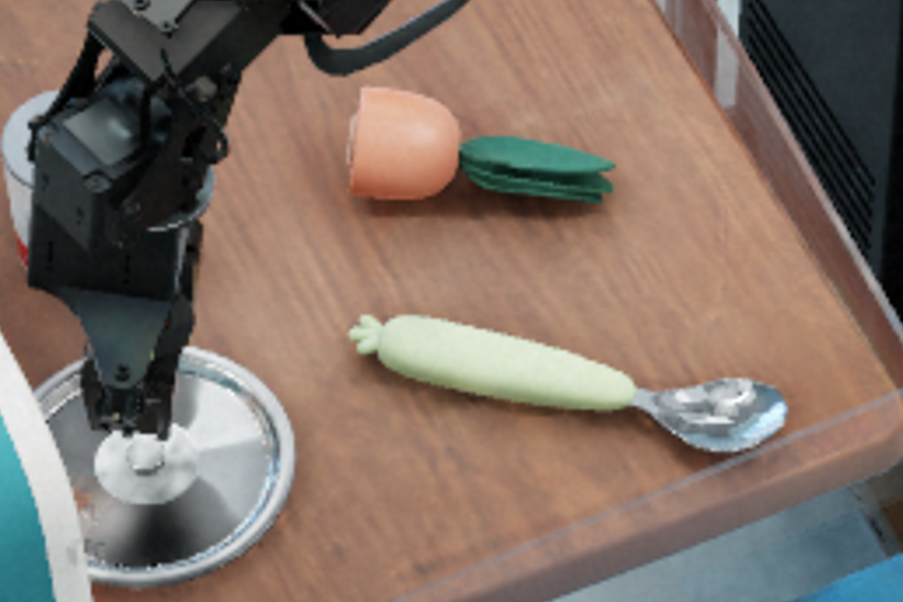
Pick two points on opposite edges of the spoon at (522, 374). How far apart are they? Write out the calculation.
True size ~ 14.9 cm
Edge pixels: (357, 343), (783, 425)
Apparent size = sqrt((783 - 357)**2 + (425 - 343)**2) = 434 px
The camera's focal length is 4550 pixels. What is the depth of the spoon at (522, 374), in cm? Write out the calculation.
Depth = focal length * true size / apparent size = 4550 * 14.9 / 434 = 156.2 cm
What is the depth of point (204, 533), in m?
1.515
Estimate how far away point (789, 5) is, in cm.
211.5
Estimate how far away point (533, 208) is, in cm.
160.9
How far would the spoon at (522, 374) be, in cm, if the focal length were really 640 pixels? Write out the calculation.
Depth = focal length * true size / apparent size = 640 * 14.9 / 434 = 22.0 cm
